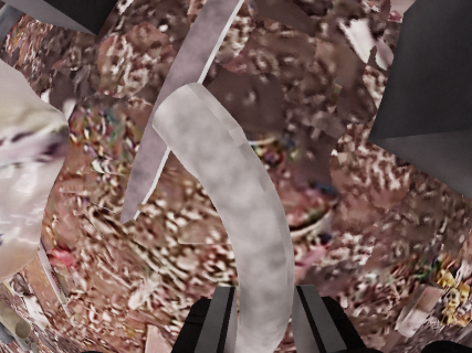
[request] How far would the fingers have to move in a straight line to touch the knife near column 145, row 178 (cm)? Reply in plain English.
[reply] Measured at the fingertips, my distance to the knife is 15.3 centimetres.
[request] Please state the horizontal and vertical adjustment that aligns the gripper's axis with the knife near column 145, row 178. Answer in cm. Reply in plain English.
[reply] The alignment correction needed for the knife near column 145, row 178 in the gripper frame is 9.4 centimetres left and 3.8 centimetres up.
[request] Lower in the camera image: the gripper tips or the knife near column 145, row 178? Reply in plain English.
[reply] In the camera image, the gripper tips appear lower than the knife near column 145, row 178.
